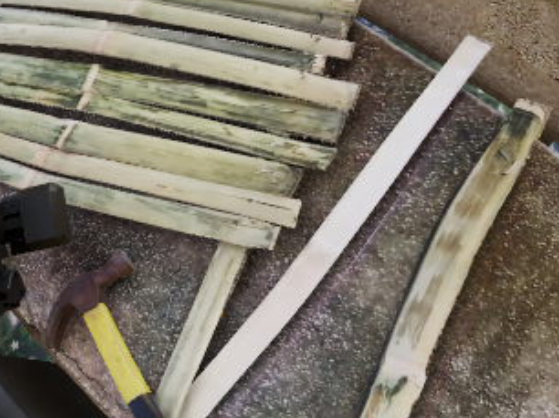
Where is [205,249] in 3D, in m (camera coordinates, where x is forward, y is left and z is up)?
(0.581, 0.078, -0.042)

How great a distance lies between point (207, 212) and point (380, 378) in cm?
23.8

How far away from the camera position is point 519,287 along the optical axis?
53.3 centimetres

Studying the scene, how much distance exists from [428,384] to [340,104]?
304 millimetres

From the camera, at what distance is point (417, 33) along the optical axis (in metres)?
0.916

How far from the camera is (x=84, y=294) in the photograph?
0.547 metres

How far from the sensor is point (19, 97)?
25.12 inches

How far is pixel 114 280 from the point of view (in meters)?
0.565

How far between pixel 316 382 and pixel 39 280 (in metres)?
0.325

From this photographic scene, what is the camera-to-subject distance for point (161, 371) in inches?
21.14

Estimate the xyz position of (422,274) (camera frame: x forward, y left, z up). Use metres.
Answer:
(0.529, -0.140, -0.065)

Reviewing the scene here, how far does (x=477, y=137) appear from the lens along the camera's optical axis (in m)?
0.587

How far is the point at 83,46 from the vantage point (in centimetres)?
63.7

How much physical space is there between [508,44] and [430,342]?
23.98 inches

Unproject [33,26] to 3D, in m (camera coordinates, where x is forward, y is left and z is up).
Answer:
(0.663, 0.328, 0.242)

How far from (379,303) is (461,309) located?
0.278 ft

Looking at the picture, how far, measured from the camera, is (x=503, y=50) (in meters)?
0.876
